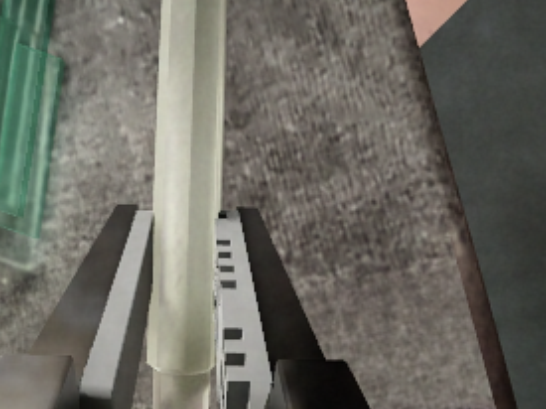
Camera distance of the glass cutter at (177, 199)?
approx. 73 millimetres

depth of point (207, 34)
approx. 78 millimetres

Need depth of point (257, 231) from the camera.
approx. 72 millimetres

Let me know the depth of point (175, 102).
approx. 76 millimetres

